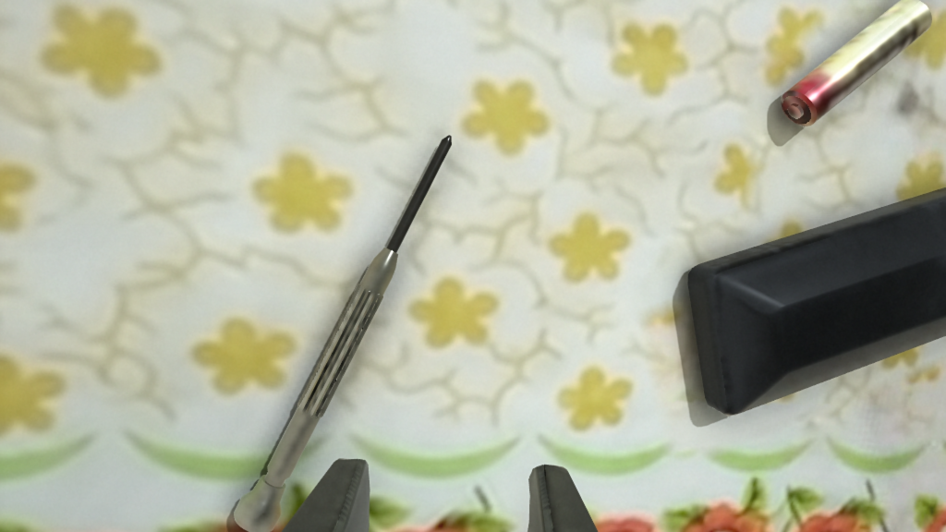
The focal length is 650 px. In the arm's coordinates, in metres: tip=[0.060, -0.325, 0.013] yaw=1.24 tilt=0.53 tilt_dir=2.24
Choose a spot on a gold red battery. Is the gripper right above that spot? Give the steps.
Gold red battery: pixel (879, 45)
Going straight down, the gripper lands at: (395, 388)
Gap right in the picture ≈ 0.111 m
Gap up in the picture ≈ 0.085 m
Picture right, in the arm's axes = (cos(yaw), sin(yaw)) = (cos(1.24), sin(1.24)) = (0.325, 0.946)
Picture up, in the arm's axes = (-sin(yaw), cos(yaw)) = (-0.946, 0.325)
Move = gap right × picture right + gap up × picture up = 0.111 × (0.325, 0.946) + 0.085 × (-0.946, 0.325) = (-0.044, 0.133) m
Target = tip + move = (0.060, -0.325) + (-0.044, 0.133) = (0.016, -0.192) m
Length of the move = √((-0.044)² + 0.133²) = 0.140 m
Lined up (within 0.02 m)? 0.140 ≥ 0.02, so no
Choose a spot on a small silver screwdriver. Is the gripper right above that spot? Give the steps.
Small silver screwdriver: pixel (369, 295)
Going straight down, the gripper lands at: (395, 388)
Gap right in the picture ≈ -0.008 m
Gap up in the picture ≈ 0.023 m
Picture right, in the arm's axes = (cos(yaw), sin(yaw)) = (cos(1.24), sin(1.24)) = (0.325, 0.946)
Picture up, in the arm's axes = (-sin(yaw), cos(yaw)) = (-0.946, 0.325)
Move = gap right × picture right + gap up × picture up = -0.008 × (0.325, 0.946) + 0.023 × (-0.946, 0.325) = (-0.024, 0.000) m
Target = tip + move = (0.060, -0.325) + (-0.024, 0.000) = (0.036, -0.325) m
Length of the move = √((-0.024)² + 0.000²) = 0.024 m
Lined up (within 0.02 m)? 0.024 ≥ 0.02, so no
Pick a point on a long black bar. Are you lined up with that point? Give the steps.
Long black bar: pixel (857, 278)
Going straight down, the gripper lands at: (395, 388)
Gap right in the picture ≈ 0.107 m
Gap up in the picture ≈ 0.029 m
Picture right, in the arm's axes = (cos(yaw), sin(yaw)) = (cos(1.24), sin(1.24)) = (0.325, 0.946)
Picture up, in the arm's axes = (-sin(yaw), cos(yaw)) = (-0.946, 0.325)
Move = gap right × picture right + gap up × picture up = 0.107 × (0.325, 0.946) + 0.029 × (-0.946, 0.325) = (0.007, 0.111) m
Target = tip + move = (0.060, -0.325) + (0.007, 0.111) = (0.067, -0.214) m
Length of the move = √(0.007² + 0.111²) = 0.111 m
Lined up (within 0.02 m)? 0.111 ≥ 0.02, so no
